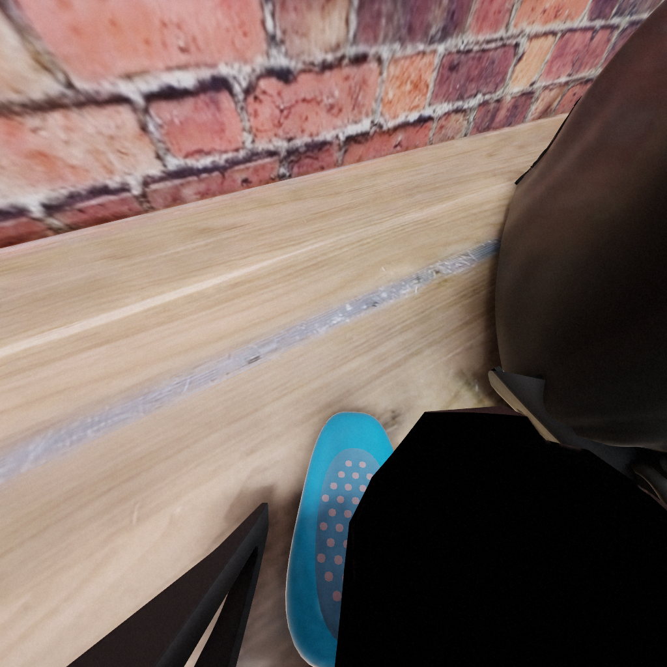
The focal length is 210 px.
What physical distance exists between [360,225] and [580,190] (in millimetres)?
184

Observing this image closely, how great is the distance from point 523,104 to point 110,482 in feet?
2.810

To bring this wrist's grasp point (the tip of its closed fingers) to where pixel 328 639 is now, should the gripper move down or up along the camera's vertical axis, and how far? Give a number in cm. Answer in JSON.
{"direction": "down", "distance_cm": 1.8}

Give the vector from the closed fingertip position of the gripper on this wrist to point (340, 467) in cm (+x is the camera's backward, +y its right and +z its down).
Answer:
(-0.1, -0.5, -2.2)

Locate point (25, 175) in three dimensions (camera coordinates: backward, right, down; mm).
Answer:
(-212, -304, -156)

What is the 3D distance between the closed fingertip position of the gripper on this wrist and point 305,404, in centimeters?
6.6

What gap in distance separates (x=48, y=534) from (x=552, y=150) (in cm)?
53.5

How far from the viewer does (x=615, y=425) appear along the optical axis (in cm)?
7.6

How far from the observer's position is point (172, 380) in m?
0.160

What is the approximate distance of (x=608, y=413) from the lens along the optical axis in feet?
0.246

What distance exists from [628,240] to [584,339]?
38mm

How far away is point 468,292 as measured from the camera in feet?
0.674

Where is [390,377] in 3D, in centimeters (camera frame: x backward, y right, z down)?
(-16.0, 4.2, 3.3)

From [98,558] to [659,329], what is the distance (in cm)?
24.8

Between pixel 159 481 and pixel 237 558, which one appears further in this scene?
pixel 159 481

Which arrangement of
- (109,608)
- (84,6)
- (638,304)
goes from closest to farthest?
1. (638,304)
2. (109,608)
3. (84,6)

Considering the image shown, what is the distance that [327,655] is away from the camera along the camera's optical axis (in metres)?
0.073

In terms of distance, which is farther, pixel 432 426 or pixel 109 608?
pixel 109 608

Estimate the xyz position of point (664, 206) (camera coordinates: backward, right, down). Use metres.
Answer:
(-0.070, 0.108, -0.041)

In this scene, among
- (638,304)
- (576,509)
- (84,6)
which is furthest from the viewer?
(84,6)

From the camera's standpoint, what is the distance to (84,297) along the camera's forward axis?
0.205m

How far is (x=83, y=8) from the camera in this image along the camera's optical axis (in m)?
0.167

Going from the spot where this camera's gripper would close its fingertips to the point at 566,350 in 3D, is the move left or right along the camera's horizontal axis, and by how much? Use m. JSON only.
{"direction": "right", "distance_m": 0.088}

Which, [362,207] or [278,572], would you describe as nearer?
[278,572]

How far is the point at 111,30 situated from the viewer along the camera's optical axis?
0.179m

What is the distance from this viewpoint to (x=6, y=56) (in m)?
0.167

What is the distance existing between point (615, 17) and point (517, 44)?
10.75 inches
